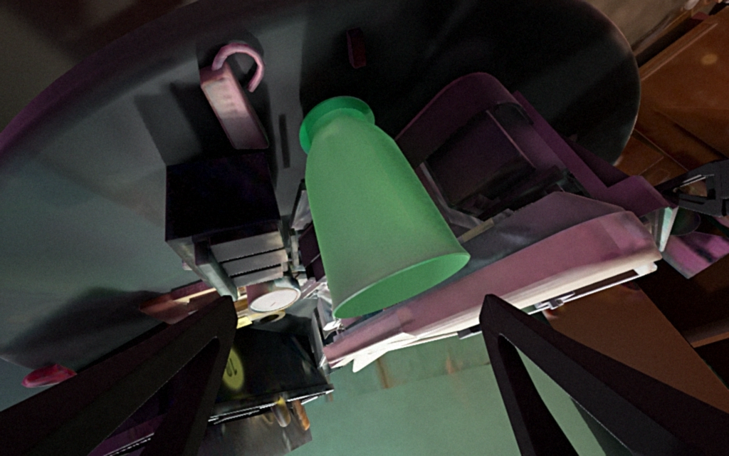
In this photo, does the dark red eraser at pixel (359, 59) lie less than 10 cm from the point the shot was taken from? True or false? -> False
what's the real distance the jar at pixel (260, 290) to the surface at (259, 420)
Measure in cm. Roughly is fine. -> 34
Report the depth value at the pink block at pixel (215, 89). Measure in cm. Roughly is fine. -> 14
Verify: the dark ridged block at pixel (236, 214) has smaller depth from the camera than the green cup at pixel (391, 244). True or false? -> False
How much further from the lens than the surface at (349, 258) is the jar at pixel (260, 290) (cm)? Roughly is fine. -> 14
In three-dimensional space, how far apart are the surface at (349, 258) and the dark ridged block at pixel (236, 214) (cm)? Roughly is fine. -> 8
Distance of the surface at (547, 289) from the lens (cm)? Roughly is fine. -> 16
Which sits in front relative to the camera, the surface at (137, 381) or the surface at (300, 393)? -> surface at (137, 381)
